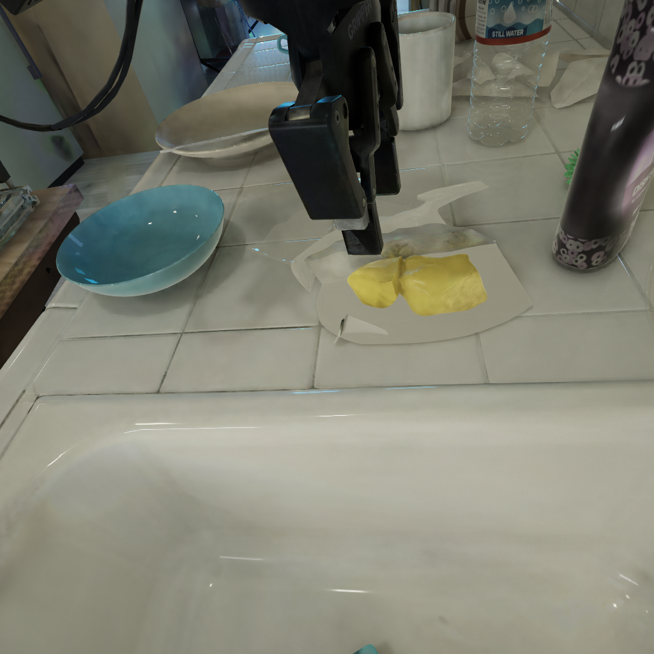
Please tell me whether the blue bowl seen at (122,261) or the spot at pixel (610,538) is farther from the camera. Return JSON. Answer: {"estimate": "blue bowl seen at (122,261)"}
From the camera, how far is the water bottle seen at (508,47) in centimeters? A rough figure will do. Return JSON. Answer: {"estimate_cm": 39}
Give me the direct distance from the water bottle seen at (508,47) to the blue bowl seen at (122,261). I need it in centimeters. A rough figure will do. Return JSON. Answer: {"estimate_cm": 41}
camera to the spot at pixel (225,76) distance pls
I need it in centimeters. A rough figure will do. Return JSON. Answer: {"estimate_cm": 79}
